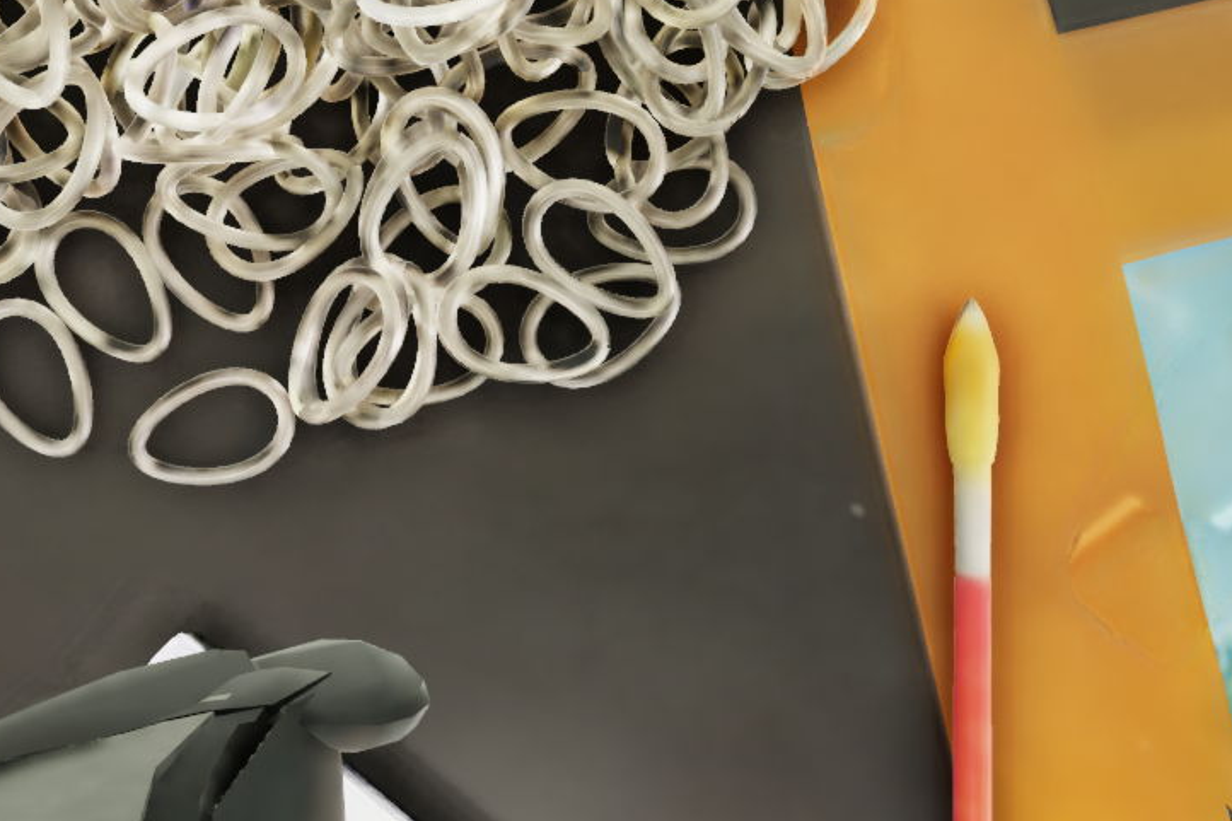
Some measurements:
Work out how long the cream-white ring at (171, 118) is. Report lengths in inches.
1.2
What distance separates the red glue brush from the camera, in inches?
8.0
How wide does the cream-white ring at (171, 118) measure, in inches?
0.8
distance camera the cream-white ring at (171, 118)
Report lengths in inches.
7.6
